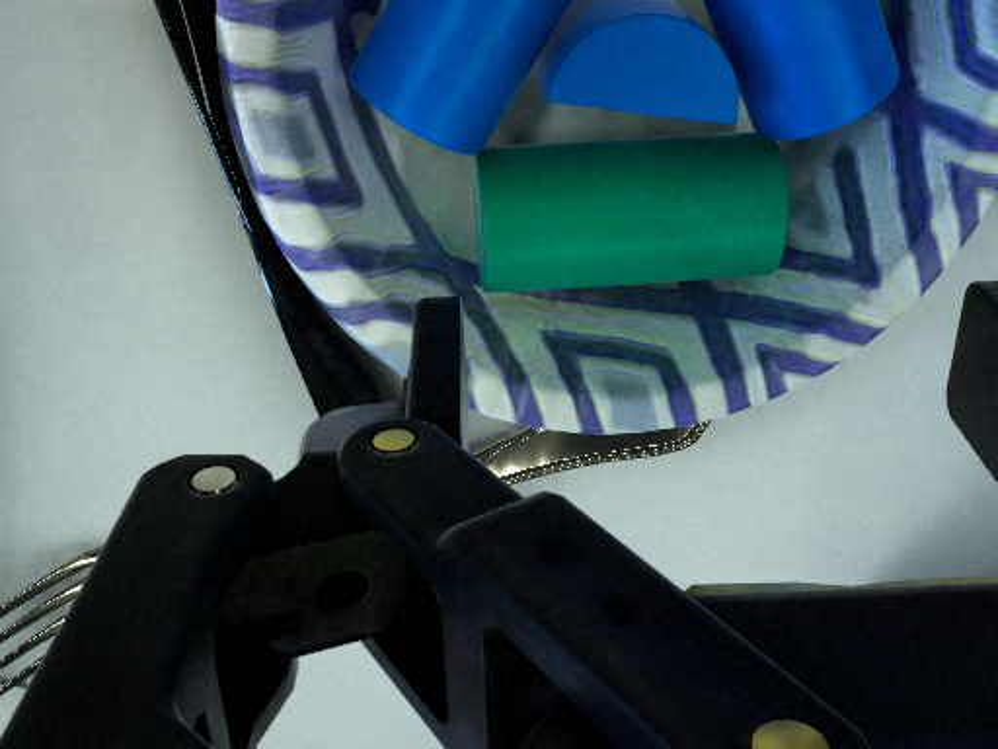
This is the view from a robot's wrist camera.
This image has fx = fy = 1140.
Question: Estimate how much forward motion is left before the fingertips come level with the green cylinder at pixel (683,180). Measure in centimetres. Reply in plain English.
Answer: The green cylinder at pixel (683,180) lies ahead of the gripper tips, along the gripper axis, by 5.4 centimetres.

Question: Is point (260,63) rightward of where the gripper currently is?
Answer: No

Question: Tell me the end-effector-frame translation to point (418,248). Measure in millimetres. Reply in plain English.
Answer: Using the gripper's own axes, the move from the fingertips to point (418,248) is 46 millimetres left, 13 millimetres down and 62 millimetres forward.

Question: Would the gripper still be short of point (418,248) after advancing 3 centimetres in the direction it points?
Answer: Yes

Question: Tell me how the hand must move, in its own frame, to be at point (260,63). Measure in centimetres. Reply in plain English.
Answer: The fingertips will meet point (260,63) after a gripper-frame move of 7.0 centimetres left, 3.0 centimetres up and 4.2 centimetres forward.

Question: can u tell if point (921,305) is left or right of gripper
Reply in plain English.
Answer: In this image, point (921,305) sits on the gripper's right.

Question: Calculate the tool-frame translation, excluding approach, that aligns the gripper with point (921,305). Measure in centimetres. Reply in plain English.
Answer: Aligning the claw with point (921,305) in the end effector's frame takes 7.1 centimetres right and 3.8 centimetres down.

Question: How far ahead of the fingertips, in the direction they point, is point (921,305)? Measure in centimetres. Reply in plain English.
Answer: To be level with point (921,305), the gripper must still advance 8.8 centimetres.

